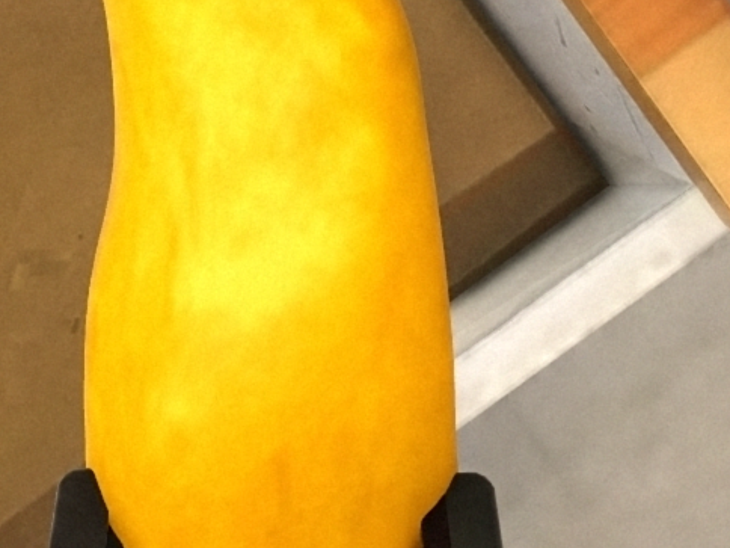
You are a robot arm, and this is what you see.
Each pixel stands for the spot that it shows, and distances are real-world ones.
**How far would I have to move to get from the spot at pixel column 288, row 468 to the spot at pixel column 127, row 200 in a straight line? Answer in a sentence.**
Taking depth into account, the spot at pixel column 288, row 468 and the spot at pixel column 127, row 200 are 2.9 centimeters apart.

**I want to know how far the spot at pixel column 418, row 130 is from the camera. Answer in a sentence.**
From the lens, the spot at pixel column 418, row 130 is about 13.8 centimeters away.

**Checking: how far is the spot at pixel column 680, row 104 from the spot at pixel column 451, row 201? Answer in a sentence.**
The straight-line distance between the spot at pixel column 680, row 104 and the spot at pixel column 451, row 201 is 8.9 centimeters.

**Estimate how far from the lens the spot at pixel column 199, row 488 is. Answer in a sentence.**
From where the picture was taken, the spot at pixel column 199, row 488 is about 12.8 centimeters away.

